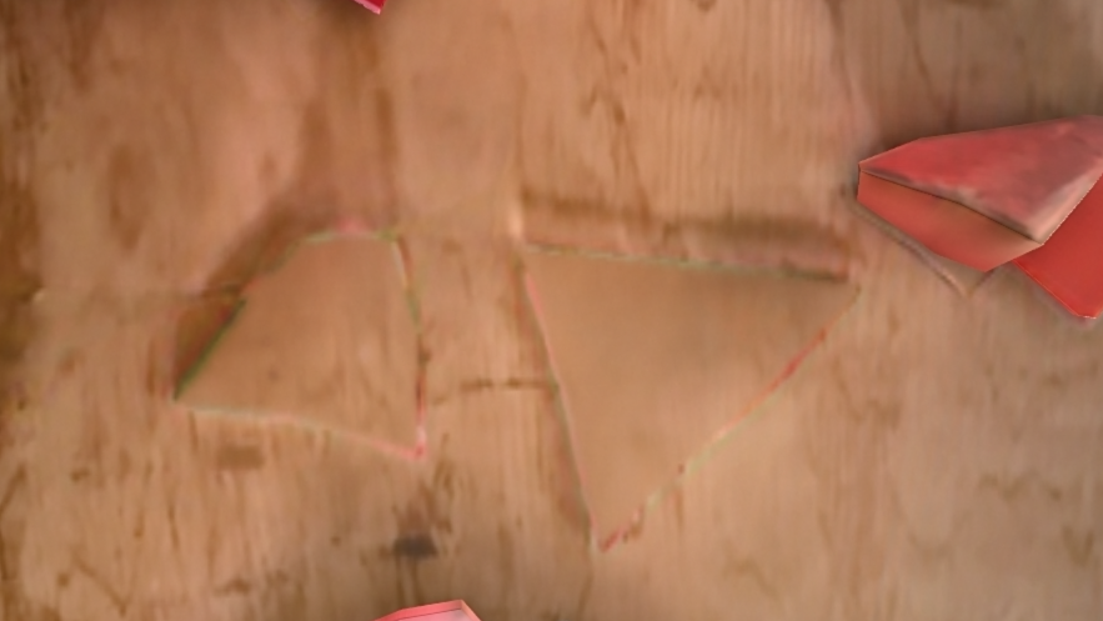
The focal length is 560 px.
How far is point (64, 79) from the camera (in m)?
0.126
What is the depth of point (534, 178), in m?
0.125
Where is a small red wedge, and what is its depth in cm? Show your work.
Position in the image: (972, 178)
Opposite edges: (983, 130), (1002, 263)
Apparent size = √((1002 - 983)² + (263 - 130)²) = 134 px
Physical size ≈ 2.8 cm
Distance from the camera = focal length · physical size / apparent size = 560 · 2.8 / 134 = 11.7 cm
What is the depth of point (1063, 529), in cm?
12.5
